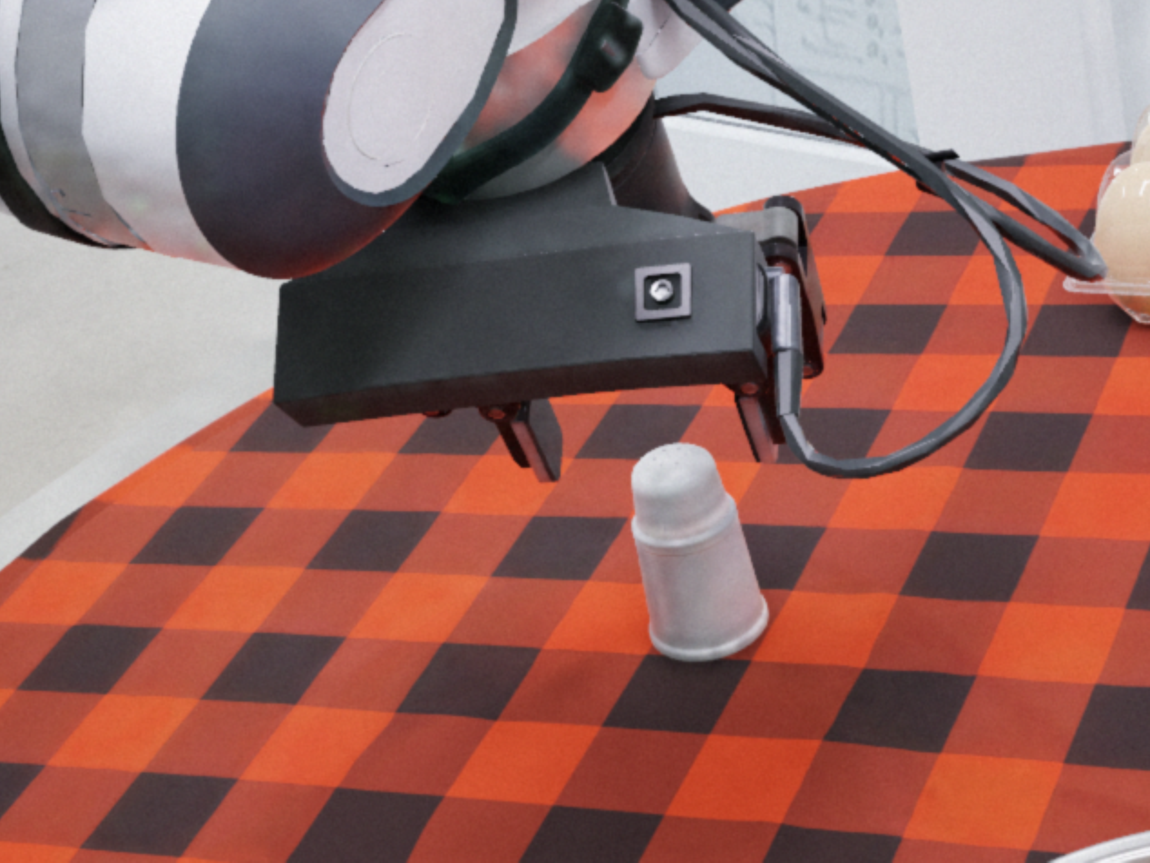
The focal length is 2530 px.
- How far should the jaws open to grab the light grey shaker?
- Approx. 3.7 cm
- From end to end, how long is the light grey shaker?
- Approx. 7.8 cm
- Say the depth of the light grey shaker.
- Approx. 85.9 cm
